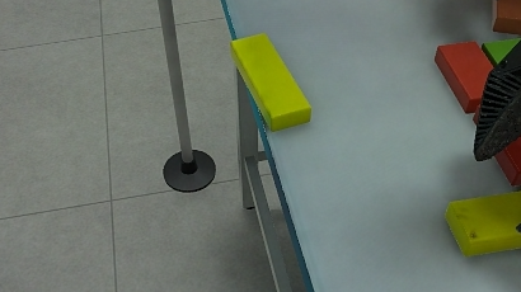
* **true width of the long yellow block near (276, 89):** 33 mm
